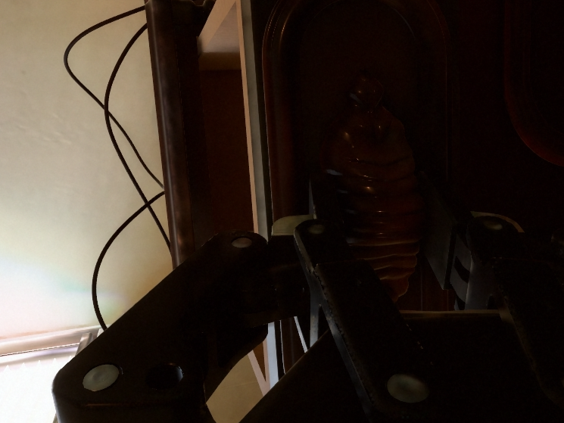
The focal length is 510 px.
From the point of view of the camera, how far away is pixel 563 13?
30.6 cm

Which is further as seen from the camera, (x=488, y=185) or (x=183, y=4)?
(x=183, y=4)

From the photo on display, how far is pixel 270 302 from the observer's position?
0.412 feet

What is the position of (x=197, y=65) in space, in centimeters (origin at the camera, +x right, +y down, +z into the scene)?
(-5.8, -10.1, 35.3)

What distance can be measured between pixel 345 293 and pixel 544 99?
277mm

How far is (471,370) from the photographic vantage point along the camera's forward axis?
85mm

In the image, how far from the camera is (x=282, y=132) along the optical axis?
0.17 meters

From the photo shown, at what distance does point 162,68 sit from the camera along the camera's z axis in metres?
0.34

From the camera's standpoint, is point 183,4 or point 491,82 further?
point 183,4

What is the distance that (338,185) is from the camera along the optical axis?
0.539 feet

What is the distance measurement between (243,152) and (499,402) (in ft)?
1.39

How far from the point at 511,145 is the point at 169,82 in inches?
8.71

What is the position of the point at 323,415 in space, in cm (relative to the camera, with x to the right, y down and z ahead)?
(0.6, 3.0, 7.6)

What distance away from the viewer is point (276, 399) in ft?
0.26

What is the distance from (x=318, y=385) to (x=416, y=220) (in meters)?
0.09

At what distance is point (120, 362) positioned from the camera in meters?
0.08

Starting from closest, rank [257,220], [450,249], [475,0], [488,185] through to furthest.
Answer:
[450,249] < [257,220] < [475,0] < [488,185]

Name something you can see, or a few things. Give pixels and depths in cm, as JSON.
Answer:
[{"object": "black cable", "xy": [83, 87], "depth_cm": 56.7}]
